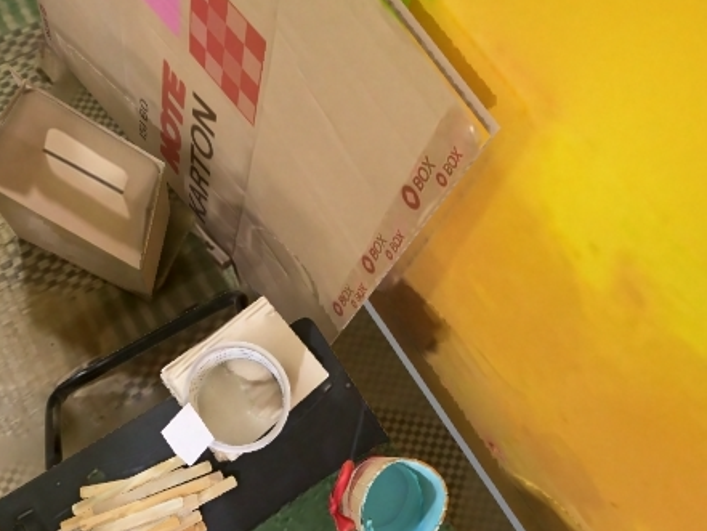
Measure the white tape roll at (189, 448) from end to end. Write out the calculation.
True size ≈ 9.5 cm
Edges: (214, 447), (258, 346)
Apparent size = √((258 - 214)² + (447 - 346)²) = 110 px
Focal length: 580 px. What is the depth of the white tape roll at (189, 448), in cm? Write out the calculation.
Depth = focal length · true size / apparent size = 580 · 9.5 / 110 = 50.1 cm
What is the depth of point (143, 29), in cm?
65.1
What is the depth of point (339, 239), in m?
0.541
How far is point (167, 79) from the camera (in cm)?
67.9
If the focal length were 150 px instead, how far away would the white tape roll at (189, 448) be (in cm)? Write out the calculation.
Depth = focal length · true size / apparent size = 150 · 9.5 / 110 = 13.0 cm
